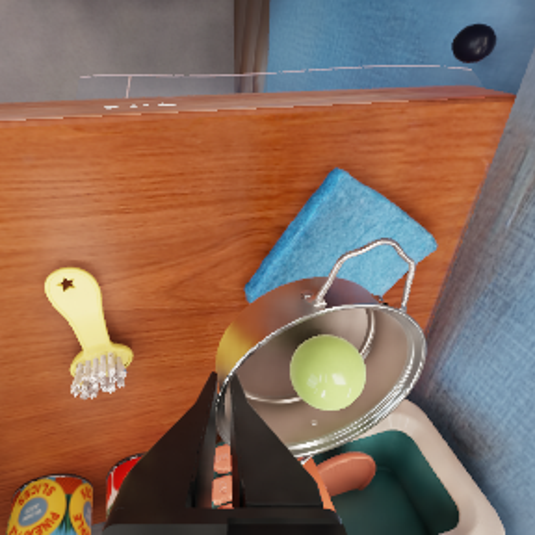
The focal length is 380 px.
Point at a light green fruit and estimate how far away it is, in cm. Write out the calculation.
Position in the image: (324, 376)
Opposite edges: (302, 397), (352, 347)
Size in the image = √((352 − 302)² + (397 − 347)²) = 71 px
True size ≈ 3.2 cm
Depth = focal length × true size / size in the image = 380 × 3.2 / 71 = 17.1 cm
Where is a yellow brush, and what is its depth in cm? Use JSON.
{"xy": [110, 365], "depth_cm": 24.5}
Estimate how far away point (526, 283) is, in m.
0.256
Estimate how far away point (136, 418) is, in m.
0.319
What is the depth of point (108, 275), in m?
0.238
